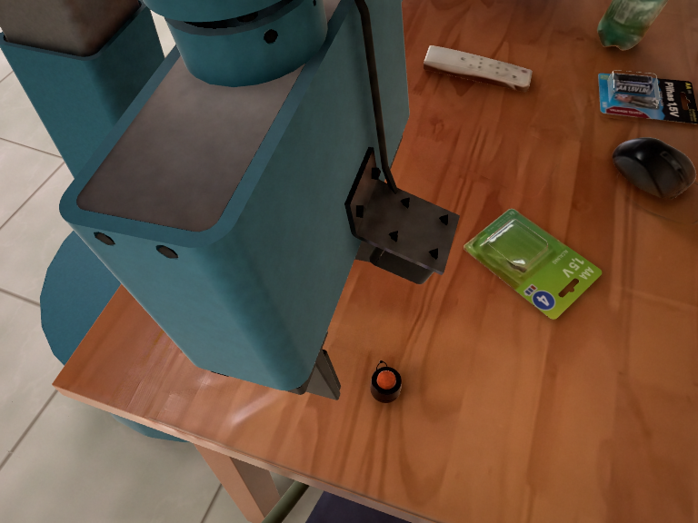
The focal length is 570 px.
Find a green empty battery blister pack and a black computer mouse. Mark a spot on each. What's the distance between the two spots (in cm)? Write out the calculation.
Green empty battery blister pack: pixel (532, 261), depth ≈ 58.1 cm
Black computer mouse: pixel (653, 156), depth ≈ 63.7 cm
Difference across the image ≈ 19.4 cm
Depth difference = 63.7 − 58.1 = 5.6 cm
Total distance = √(difference across the image² + depth difference²) = √(19.4² + 5.6²) = 20.2 cm
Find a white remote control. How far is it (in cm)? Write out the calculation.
Position in the image: (453, 62)
Edge pixels: (425, 56), (530, 80)
Apparent size = √((530 − 425)² + (80 − 56)²) = 108 px
Real size ≈ 14.3 cm
Depth = focal length × real size ÷ apparent size = 570 × 14.3 ÷ 108 = 75.5 cm
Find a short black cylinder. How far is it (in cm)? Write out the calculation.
Position in the image: (381, 379)
Edge pixels: (378, 400), (394, 368)
Apparent size = √((394 − 378)² + (400 − 368)²) = 36 px
Real size ≈ 3.1 cm
Depth = focal length × real size ÷ apparent size = 570 × 3.1 ÷ 36 = 49.1 cm
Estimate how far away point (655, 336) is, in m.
0.540
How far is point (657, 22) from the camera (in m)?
0.846
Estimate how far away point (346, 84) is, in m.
0.171
